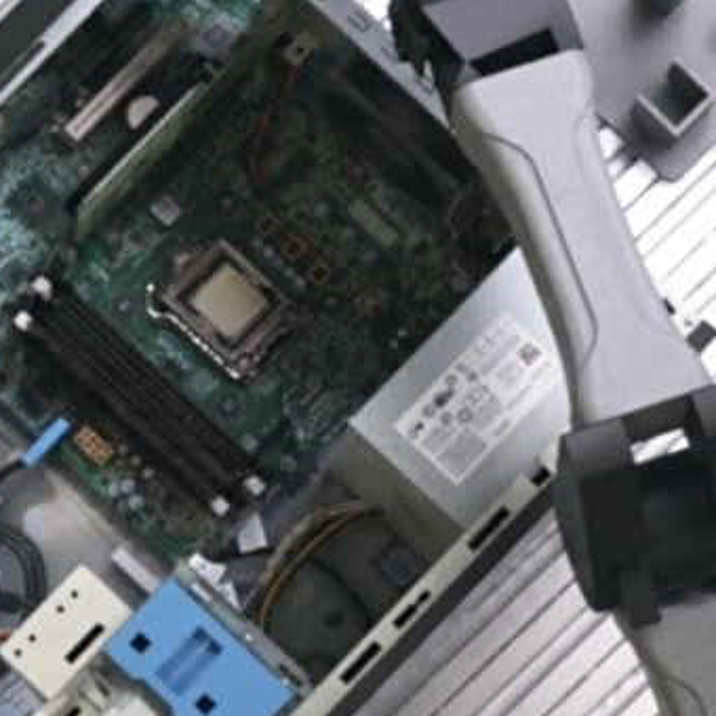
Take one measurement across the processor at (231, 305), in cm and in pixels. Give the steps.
Actual size ≈ 3.7 cm
Edge pixels: (200, 275), (252, 324)
Apparent size = √((252 - 200)² + (324 - 275)²) = 71 px
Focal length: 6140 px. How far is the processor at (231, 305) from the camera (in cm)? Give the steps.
Distance from the camera = focal length × actual size / apparent size = 6140 × 3.7 / 71 = 320.0 cm
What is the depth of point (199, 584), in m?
3.006
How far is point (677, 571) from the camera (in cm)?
289.8
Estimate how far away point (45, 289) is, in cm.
315.8
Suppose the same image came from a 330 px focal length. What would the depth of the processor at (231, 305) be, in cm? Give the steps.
Distance from the camera = focal length × actual size / apparent size = 330 × 3.7 / 71 = 17.2 cm
